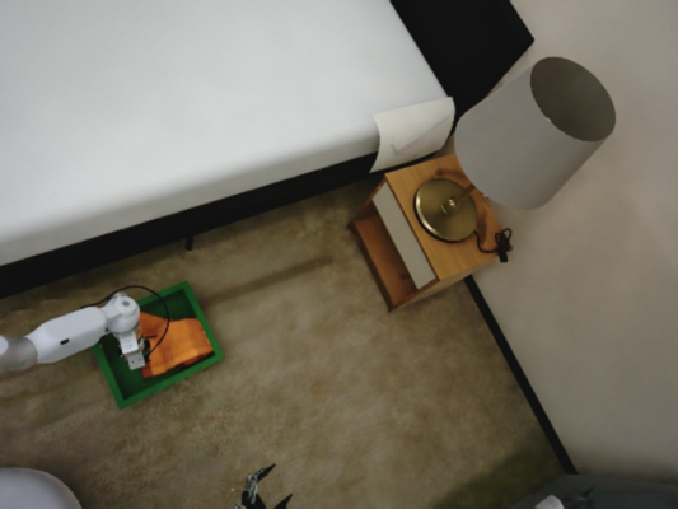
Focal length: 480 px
What's the depth of the spot at (x=585, y=430) in this frame, in feet?
=> 5.8 feet
Length of the straight line joining the bedside lamp @ (x=552, y=111) and the spot at (x=370, y=429), in feet?
=> 4.0 feet
What is the true 3D distance from the spot at (x=66, y=443) to the bedside stand @ (x=419, y=270), in feet?
=> 4.0 feet
what's the gap in depth from the bedside lamp @ (x=552, y=111) to the bedside stand @ (x=419, y=270)
(Unit: feet)
=> 1.0 feet
camera to the spot at (x=370, y=429) longer than camera to the spot at (x=621, y=155)? (Y/N)
=> Y
Less than 2 feet between the lens and the spot at (x=224, y=407)? (Y/N)
=> N
